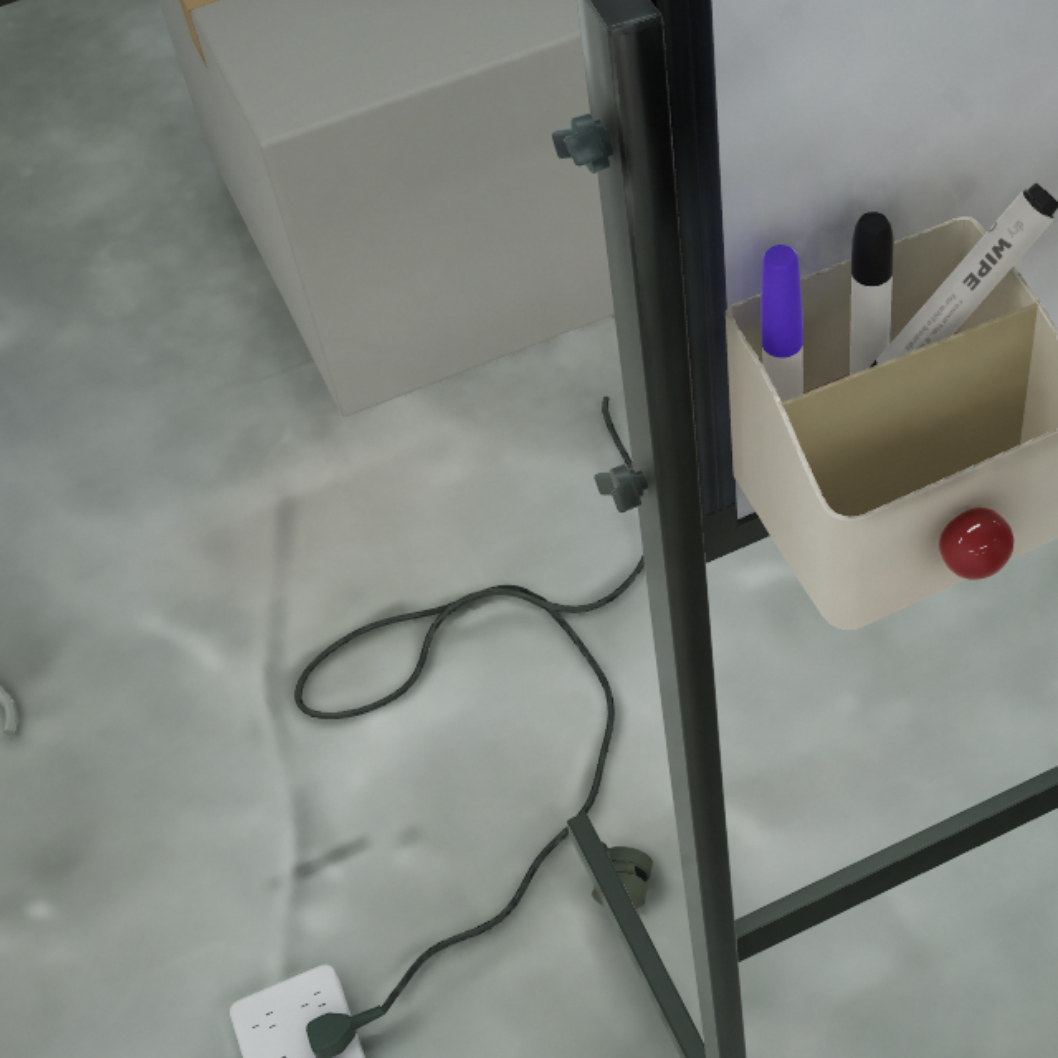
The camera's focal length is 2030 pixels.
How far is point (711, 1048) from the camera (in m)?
1.418
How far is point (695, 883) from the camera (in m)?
1.202
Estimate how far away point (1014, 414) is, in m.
0.880
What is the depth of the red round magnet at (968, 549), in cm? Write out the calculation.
Actual size ≈ 3.0 cm
Edge pixels: (946, 565), (1008, 523)
Apparent size = √((1008 − 946)² + (565 − 523)²) = 75 px
Depth = focal length × actual size ÷ apparent size = 2030 × 3.0 ÷ 75 = 81.2 cm
